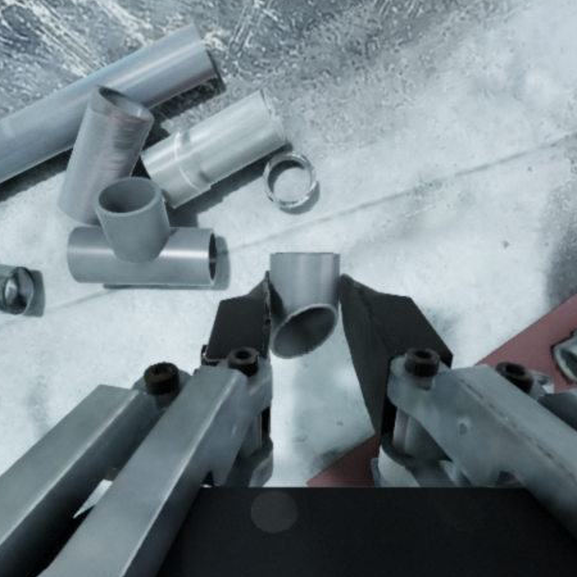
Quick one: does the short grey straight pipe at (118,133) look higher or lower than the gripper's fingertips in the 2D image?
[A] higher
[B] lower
[A] higher
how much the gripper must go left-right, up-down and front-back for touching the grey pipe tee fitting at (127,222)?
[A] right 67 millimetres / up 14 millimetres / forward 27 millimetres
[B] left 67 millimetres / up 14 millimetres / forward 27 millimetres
[B] left 67 millimetres / up 14 millimetres / forward 27 millimetres
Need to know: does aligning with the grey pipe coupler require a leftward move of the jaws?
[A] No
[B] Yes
[B] Yes
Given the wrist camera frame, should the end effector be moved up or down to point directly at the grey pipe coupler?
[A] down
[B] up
[B] up
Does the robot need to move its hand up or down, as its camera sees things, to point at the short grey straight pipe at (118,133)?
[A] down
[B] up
[B] up
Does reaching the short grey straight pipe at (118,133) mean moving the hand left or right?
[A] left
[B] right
[A] left
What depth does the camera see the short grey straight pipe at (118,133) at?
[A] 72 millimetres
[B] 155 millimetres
[B] 155 millimetres
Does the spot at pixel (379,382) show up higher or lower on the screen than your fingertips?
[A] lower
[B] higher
[A] lower
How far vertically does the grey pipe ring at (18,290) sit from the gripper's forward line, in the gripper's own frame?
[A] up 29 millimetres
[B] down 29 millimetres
[B] down 29 millimetres
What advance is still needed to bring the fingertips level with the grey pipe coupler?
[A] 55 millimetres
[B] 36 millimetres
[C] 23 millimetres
[A] 55 millimetres
